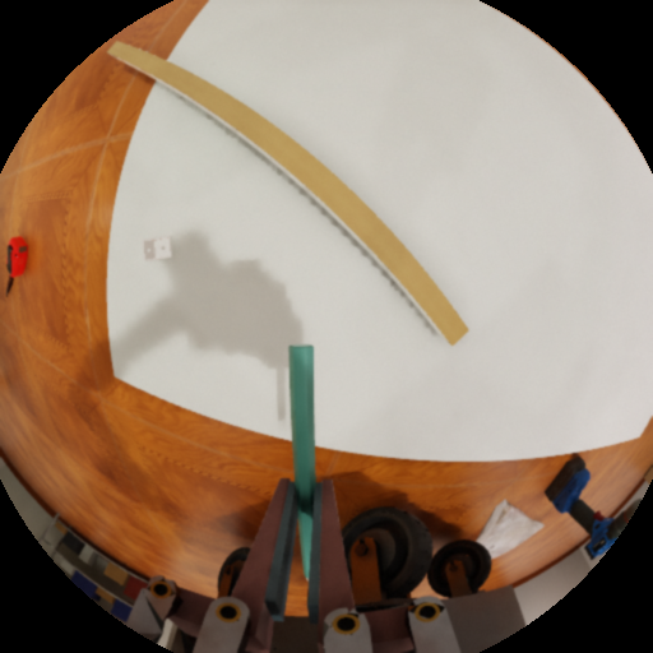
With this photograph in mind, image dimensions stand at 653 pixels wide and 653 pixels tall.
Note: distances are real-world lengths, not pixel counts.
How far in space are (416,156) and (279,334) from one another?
0.20 metres

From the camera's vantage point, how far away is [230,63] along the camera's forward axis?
5.24 inches

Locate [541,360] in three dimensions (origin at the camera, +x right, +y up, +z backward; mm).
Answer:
(272, -43, -229)

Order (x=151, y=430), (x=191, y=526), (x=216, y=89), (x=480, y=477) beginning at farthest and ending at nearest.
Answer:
(x=191, y=526) → (x=480, y=477) → (x=151, y=430) → (x=216, y=89)

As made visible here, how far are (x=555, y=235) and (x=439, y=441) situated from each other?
0.937ft

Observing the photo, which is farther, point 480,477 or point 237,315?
point 480,477

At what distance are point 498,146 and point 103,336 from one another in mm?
529

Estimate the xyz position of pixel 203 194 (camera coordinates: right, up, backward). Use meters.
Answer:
(-0.110, 0.118, -0.182)

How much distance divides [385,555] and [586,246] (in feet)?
1.61

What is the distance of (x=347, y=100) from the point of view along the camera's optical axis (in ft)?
0.50

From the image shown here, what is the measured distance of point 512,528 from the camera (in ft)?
1.35

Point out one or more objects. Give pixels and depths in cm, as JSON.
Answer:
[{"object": "green pencil", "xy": [302, 443], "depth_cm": 8.5}, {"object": "beige wooden strip", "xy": [364, 220], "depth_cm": 16.2}, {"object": "white bracket", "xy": [158, 246], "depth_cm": 19.4}, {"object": "blue power drill", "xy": [559, 481], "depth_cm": 34.0}]

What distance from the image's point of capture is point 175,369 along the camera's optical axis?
0.783 feet

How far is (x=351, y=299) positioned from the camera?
21.1 cm

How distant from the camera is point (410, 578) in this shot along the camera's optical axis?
0.18 meters

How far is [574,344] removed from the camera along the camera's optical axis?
0.728 feet

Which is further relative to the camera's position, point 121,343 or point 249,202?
point 121,343

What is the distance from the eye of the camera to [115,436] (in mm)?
318
